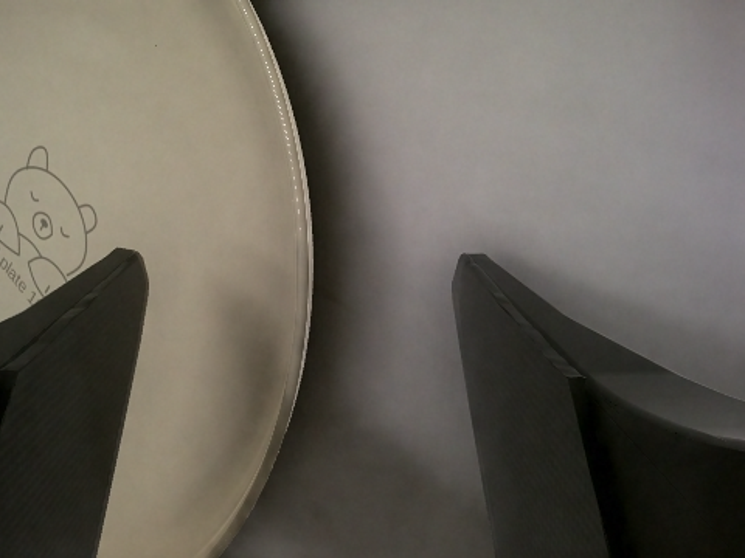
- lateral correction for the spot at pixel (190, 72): 3 cm left
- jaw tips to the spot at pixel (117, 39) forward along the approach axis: 7 cm
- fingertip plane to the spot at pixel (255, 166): 3 cm
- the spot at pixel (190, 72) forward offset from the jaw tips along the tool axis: 5 cm
